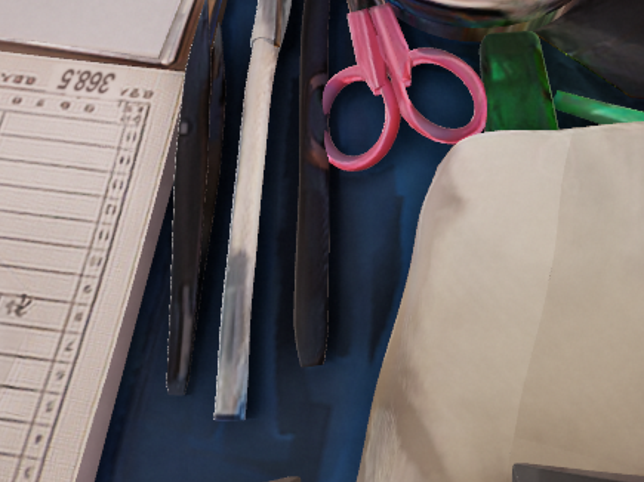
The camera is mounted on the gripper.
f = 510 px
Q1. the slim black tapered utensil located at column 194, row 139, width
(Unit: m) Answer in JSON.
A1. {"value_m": 0.013}

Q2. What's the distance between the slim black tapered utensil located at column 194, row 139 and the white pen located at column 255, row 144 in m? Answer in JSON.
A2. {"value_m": 0.017}

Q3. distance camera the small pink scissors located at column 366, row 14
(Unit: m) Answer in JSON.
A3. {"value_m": 0.169}

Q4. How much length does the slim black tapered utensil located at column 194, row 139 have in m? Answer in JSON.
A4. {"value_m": 0.108}

